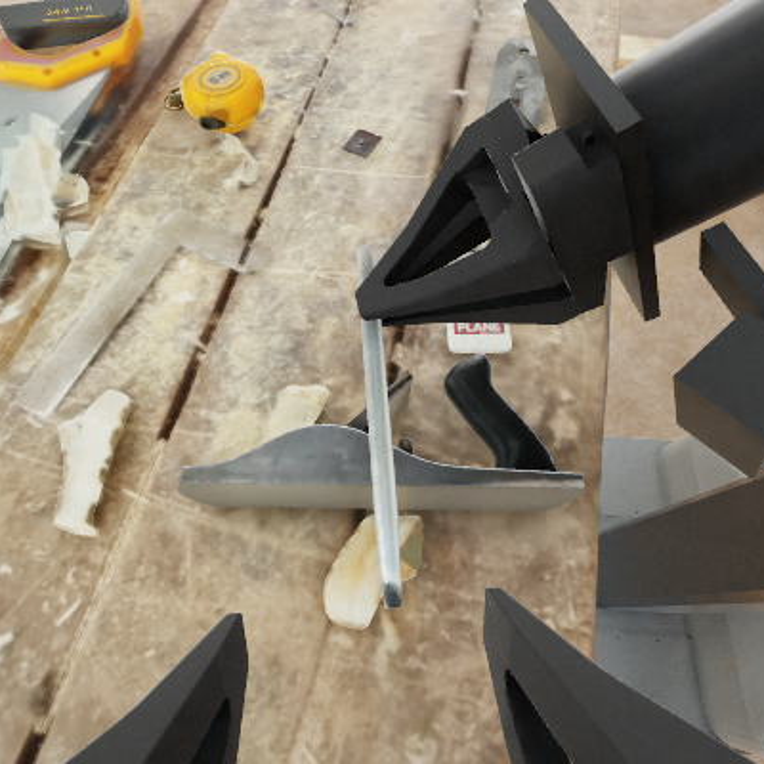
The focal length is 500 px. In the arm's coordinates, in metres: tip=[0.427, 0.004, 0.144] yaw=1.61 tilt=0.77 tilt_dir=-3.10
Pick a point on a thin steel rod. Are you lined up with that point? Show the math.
Thin steel rod: at (375, 344)
Spot straight below the gripper: (367, 619)
Error right in the picture ≈ 0.009 m
Error up in the picture ≈ 0.098 m
Picture right, in the arm's axes = (cos(yaw), sin(yaw)) = (cos(1.61), sin(1.61)) = (-0.039, 0.999)
Picture up, in the arm's axes = (-sin(yaw), cos(yaw)) = (-0.999, -0.039)
Move = error right × picture right + error up × picture up = 0.009 × (-0.039, 0.999) + 0.098 × (-0.999, -0.039) = (-0.098, 0.005) m
Target = tip + move = (0.427, 0.004) + (-0.098, 0.005) = (0.329, 0.009) m
Length of the move = √((-0.098)² + 0.005²) = 0.098 m
Lined up (within 0.02 m)? 0.098 ≥ 0.02, so no
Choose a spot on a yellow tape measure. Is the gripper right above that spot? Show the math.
Yellow tape measure: at (239, 100)
Spot straight below the gripper: (367, 619)
Error right in the picture ≈ -0.088 m
Error up in the picture ≈ 0.397 m
Picture right, in the arm's axes = (cos(yaw), sin(yaw)) = (cos(1.61), sin(1.61)) = (-0.039, 0.999)
Picture up, in the arm's axes = (-sin(yaw), cos(yaw)) = (-0.999, -0.039)
Move = error right × picture right + error up × picture up = -0.088 × (-0.039, 0.999) + 0.397 × (-0.999, -0.039) = (-0.393, -0.103) m
Target = tip + move = (0.427, 0.004) + (-0.393, -0.103) = (0.034, -0.099) m
Length of the move = √((-0.393)² + (-0.103)²) = 0.406 m
Lined up (within 0.02 m)? 0.406 ≥ 0.02, so no
